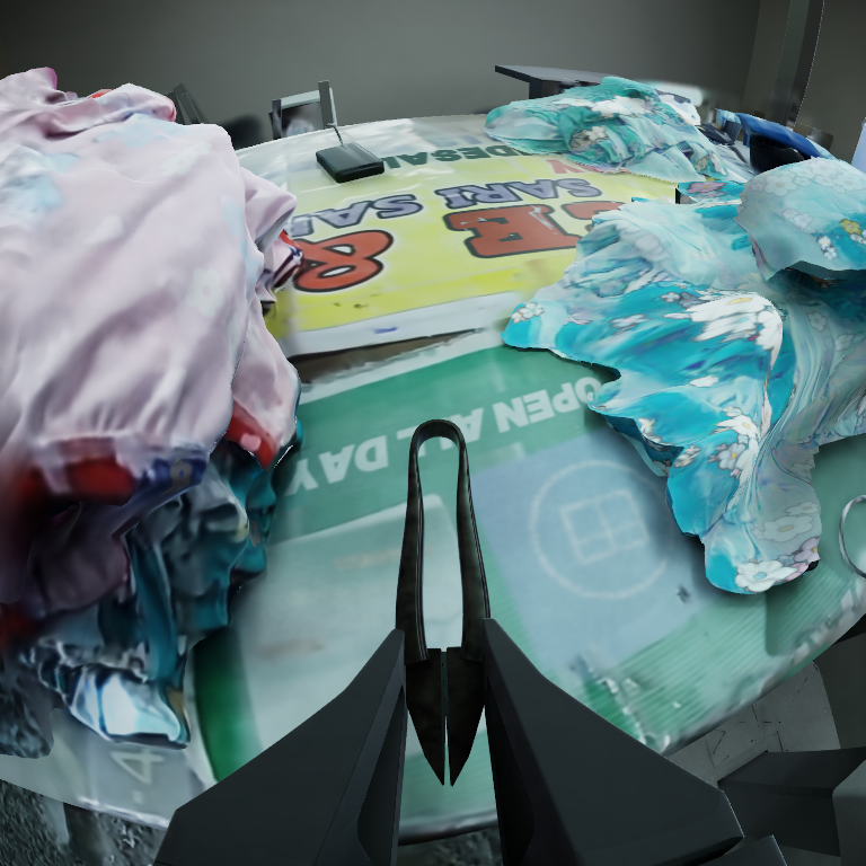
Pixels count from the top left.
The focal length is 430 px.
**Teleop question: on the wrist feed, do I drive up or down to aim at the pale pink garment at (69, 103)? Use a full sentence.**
Per the wrist feed, pointing the jaws at the pale pink garment at (69, 103) needs a move up.

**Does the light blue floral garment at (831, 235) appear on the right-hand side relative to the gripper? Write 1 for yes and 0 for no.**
1

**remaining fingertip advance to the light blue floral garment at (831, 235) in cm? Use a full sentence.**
For the fingertips to be even with the light blue floral garment at (831, 235), the arm must advance 9cm.

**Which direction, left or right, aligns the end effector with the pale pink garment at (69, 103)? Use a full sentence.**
The side of the gripper that the pale pink garment at (69, 103) is on is the left.

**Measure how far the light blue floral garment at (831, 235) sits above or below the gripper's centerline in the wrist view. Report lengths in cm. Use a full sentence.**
According to the wrist camera, the light blue floral garment at (831, 235) sits relative to the claw's center line at 14cm up.

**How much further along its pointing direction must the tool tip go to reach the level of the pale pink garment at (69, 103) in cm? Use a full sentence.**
In the gripper's forward direction, the gap from the tips to the pale pink garment at (69, 103) measures 11cm.

